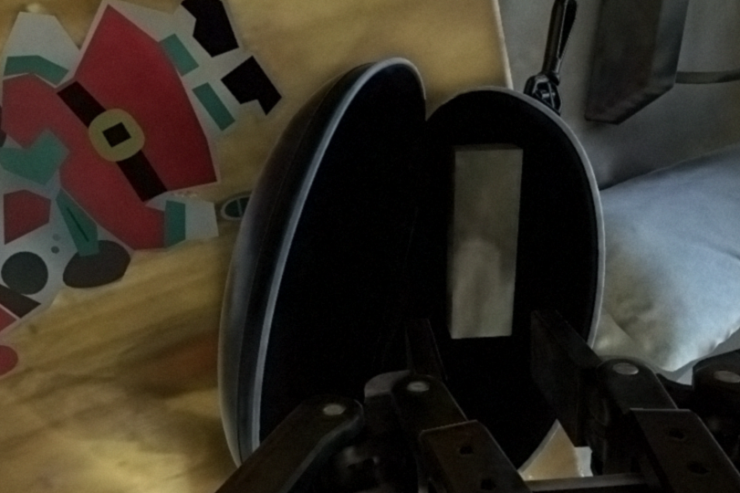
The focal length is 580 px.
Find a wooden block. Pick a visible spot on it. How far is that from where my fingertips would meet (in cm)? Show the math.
Where the fingertips would meet: at (479, 345), depth ≈ 17.0 cm
Wooden block: at (478, 312), depth ≈ 22.9 cm
Forward = object depth - fingertip depth = 22.9 - 17.0 = 5.9 cm
Right of the fingertips ≈ 1.0 cm
Down from the fingertips ≈ -0.6 cm
Total distance = √(forward² + right² + down²) = √(5.9² + 1.0² + (-0.6)²) = 6.0 cm
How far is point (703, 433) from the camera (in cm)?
9.3
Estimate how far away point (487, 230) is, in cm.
21.6
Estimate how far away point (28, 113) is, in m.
0.186
